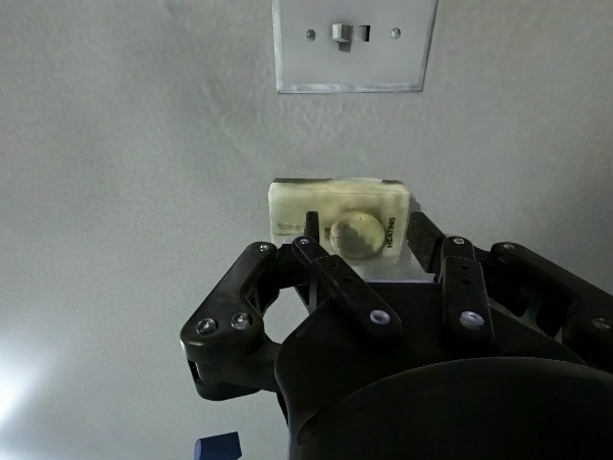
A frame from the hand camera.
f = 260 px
The thermostat dial at pixel x=351, y=227 and the spot at x=69, y=234: which of them is farther from the lens?

The spot at x=69, y=234.

how far away is the light switch at pixel x=342, y=33 from the camera in this shot

17.9 centimeters.

From where this photo was taken, how far away is the spot at x=146, y=251?

27.9 centimeters.

Which is nearest the camera out of the spot at x=442, y=77 and the spot at x=189, y=404?

The spot at x=442, y=77.

Can you measure the light switch at pixel x=342, y=33 to the thermostat dial at pixel x=351, y=227?

13.5 centimeters.

Quick check: how far is the spot at x=189, y=404 from the spot at x=116, y=121?

40.5 centimeters.

